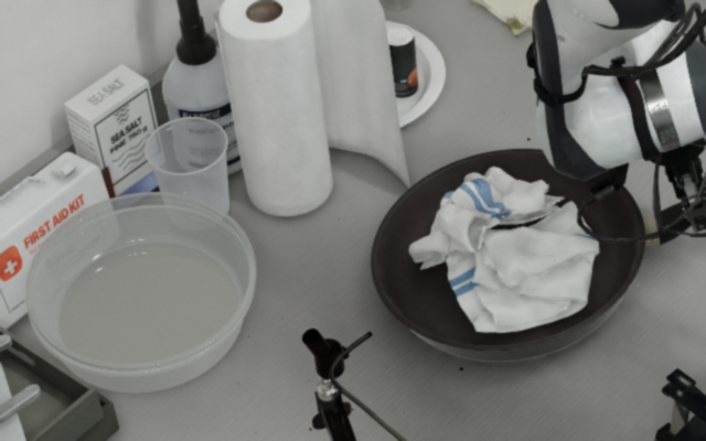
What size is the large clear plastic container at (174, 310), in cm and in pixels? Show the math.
Physical span ≈ 26.0 cm
Edges: (26, 292), (253, 292)
Span in the image = 253 − 26 = 227 px
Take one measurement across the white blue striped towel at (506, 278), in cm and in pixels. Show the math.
Physical span ≈ 16.8 cm
Edges: (455, 296), (598, 249)
Span in the image = √((598 − 455)² + (296 − 249)²) = 151 px
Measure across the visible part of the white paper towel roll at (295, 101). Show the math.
Physical span ≈ 19.3 cm
Edges: (231, 111), (394, 87)
Span in the image = √((394 − 231)² + (111 − 87)²) = 165 px
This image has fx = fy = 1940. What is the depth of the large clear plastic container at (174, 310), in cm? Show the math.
Distance = focal length × physical span / span in the image = 1940 × 26.0 / 227 = 222.2 cm
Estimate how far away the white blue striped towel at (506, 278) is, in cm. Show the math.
Distance = focal length × physical span / span in the image = 1940 × 16.8 / 151 = 215.8 cm
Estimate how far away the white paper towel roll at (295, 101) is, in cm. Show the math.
Distance = focal length × physical span / span in the image = 1940 × 19.3 / 165 = 226.9 cm
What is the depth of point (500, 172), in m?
2.278
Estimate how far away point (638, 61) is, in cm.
191.6
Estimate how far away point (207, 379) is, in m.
2.192
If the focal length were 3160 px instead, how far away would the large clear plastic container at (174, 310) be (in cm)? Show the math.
Distance = focal length × physical span / span in the image = 3160 × 26.0 / 227 = 361.9 cm
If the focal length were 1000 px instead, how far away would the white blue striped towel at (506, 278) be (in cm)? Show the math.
Distance = focal length × physical span / span in the image = 1000 × 16.8 / 151 = 111.3 cm
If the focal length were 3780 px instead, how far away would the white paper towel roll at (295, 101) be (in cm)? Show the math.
Distance = focal length × physical span / span in the image = 3780 × 19.3 / 165 = 442.1 cm
